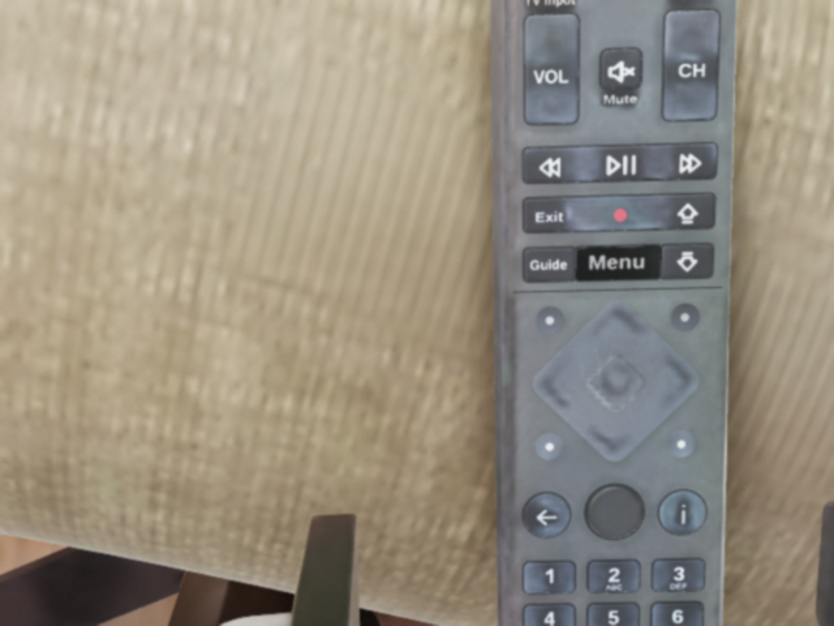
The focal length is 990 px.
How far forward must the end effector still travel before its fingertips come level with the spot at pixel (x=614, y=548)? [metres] 0.032 m
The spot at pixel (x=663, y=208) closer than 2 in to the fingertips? No
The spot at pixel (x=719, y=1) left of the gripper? No
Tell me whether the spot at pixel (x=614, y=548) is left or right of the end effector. Right
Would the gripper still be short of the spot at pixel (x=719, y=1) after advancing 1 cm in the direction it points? Yes
